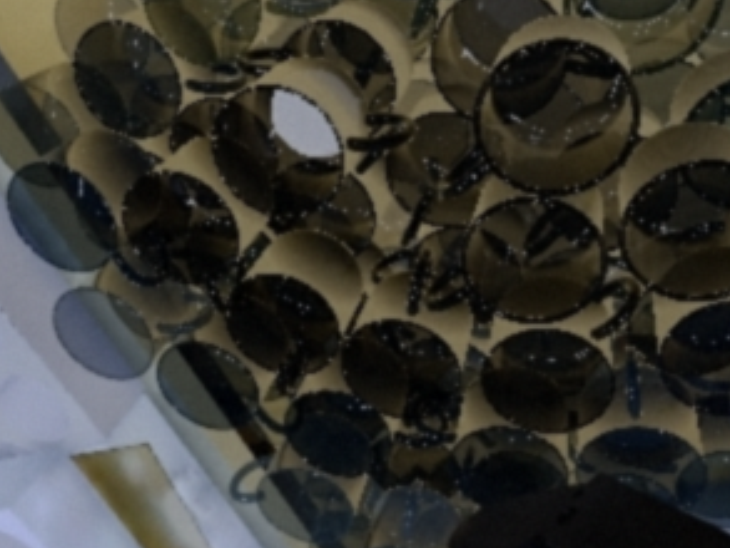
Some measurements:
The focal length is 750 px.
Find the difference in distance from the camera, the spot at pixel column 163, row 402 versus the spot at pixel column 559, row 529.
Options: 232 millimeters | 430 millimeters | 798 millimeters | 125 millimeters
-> 430 millimeters
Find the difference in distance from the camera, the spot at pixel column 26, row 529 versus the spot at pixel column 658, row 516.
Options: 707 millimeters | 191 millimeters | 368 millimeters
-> 368 millimeters
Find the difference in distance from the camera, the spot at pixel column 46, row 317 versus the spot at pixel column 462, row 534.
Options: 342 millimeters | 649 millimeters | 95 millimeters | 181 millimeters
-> 342 millimeters
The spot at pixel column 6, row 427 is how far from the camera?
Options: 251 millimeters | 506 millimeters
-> 506 millimeters
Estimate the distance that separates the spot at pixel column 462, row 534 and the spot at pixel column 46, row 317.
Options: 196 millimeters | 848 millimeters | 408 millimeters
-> 408 millimeters
